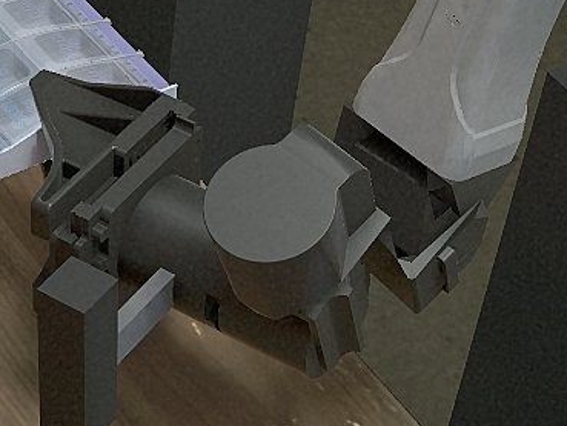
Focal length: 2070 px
For this image, determine the depth of pixel <375, 46>. In m, please. Just the number.
Answer: 2.53
how far is it pixel <375, 46> to pixel <407, 223>
In m, please. Just the number.
Answer: 1.60
whether pixel <450, 329> is farther from the viewer than pixel <407, 223>
Answer: yes
